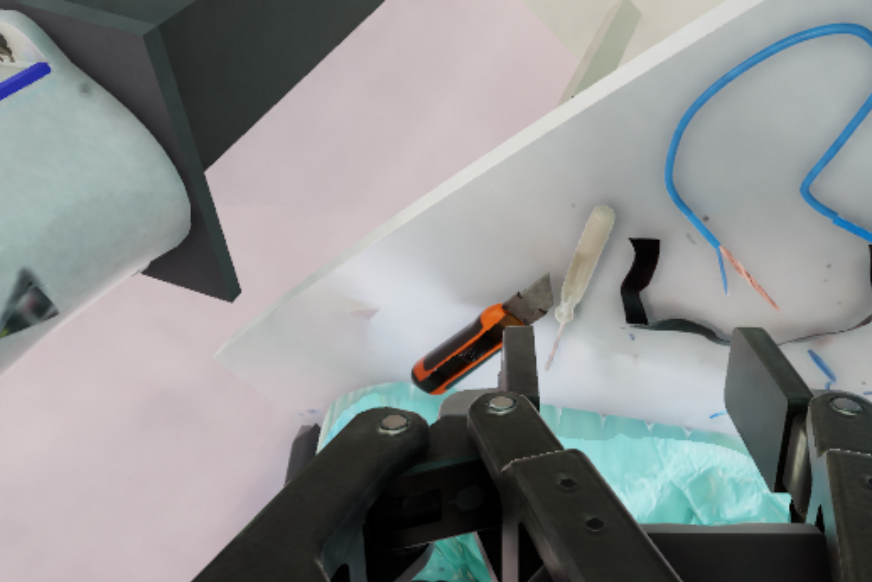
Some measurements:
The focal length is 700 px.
In the image from the wrist camera, what shift lines the gripper up on the surface at (719,441)? No need to be exact. Answer: 10 cm to the right; 16 cm down
What's the lateral misalignment of the black strip at (640,264) relative to the jaws? No need to be exact. Answer: 4 cm to the right
Project the fingertip-to-surface at (719,441) vector onto the approach axis: how long is it? No need to be exact. Answer: 22 cm
